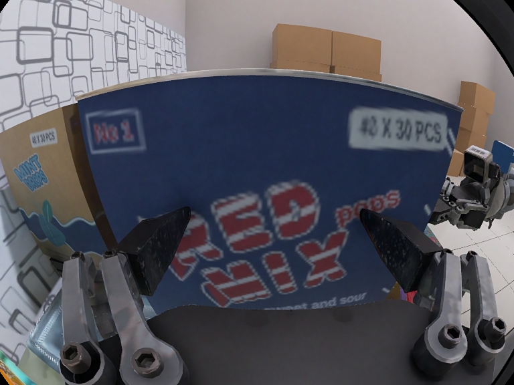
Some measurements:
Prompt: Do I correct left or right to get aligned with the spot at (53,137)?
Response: Left

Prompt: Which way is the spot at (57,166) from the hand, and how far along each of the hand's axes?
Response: Left by 26.5 centimetres; up by 2.0 centimetres; forward by 6.0 centimetres

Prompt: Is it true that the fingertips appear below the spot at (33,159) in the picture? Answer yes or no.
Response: Yes

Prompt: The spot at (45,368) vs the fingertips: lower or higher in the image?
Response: Lower

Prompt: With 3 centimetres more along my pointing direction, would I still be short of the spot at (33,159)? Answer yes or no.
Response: Yes

